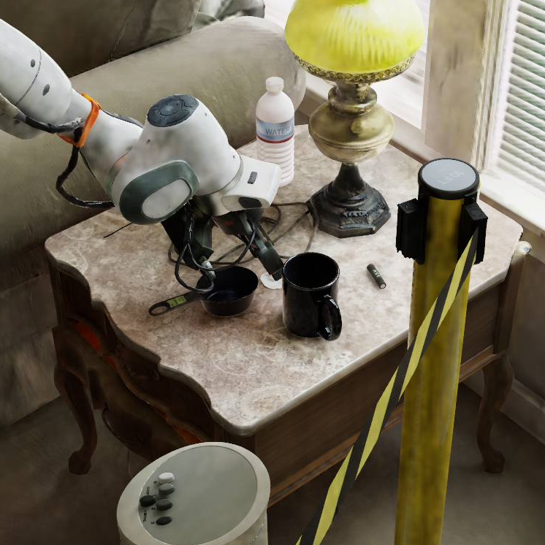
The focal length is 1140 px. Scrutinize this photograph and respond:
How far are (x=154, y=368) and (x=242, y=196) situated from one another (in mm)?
323

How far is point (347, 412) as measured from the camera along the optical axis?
1752 mm

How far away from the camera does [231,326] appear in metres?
1.696

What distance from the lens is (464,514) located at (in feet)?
6.950

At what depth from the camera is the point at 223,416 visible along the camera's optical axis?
1.561 m

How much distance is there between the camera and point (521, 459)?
7.274 ft

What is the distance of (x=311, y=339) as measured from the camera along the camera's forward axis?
167.5cm

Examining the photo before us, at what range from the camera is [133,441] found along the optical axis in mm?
1775

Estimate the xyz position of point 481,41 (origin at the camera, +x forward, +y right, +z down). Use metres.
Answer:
(1.901, 0.346, -0.384)

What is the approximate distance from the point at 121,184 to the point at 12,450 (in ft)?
3.050

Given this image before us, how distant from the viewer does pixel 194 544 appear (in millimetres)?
1192

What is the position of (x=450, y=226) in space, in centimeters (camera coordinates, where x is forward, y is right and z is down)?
(118.9, 18.4, -4.8)

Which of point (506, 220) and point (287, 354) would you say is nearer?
point (287, 354)

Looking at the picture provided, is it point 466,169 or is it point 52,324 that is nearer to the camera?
point 466,169

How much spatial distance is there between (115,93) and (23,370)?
0.615 meters

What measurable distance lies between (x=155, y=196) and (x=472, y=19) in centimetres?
70.4

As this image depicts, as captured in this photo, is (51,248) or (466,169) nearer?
(466,169)

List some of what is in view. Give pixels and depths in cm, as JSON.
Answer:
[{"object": "black measuring cup", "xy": [239, 298], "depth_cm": 174.1}, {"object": "yellow glass shade", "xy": [361, 11], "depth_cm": 159.7}, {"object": "table lamp", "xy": [356, 120], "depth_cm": 174.5}, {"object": "water bottle", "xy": [273, 150], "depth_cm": 190.6}, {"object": "black mug", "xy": [315, 271], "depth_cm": 169.1}]
